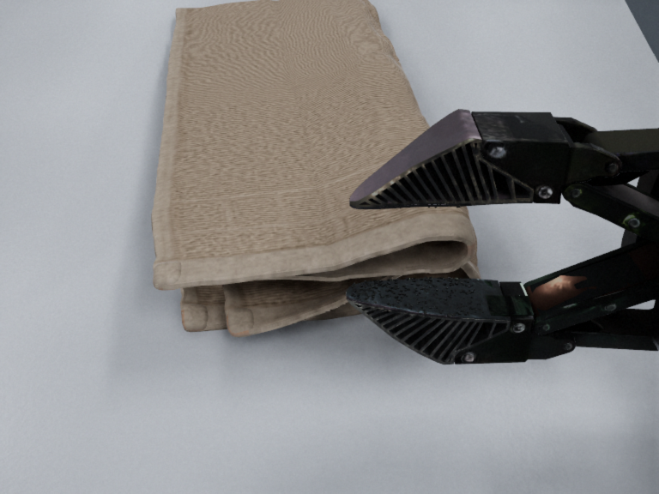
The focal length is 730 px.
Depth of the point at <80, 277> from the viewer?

About 424 mm from the camera.

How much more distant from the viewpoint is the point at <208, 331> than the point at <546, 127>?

Approximately 129 mm.

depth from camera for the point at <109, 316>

About 402 mm.

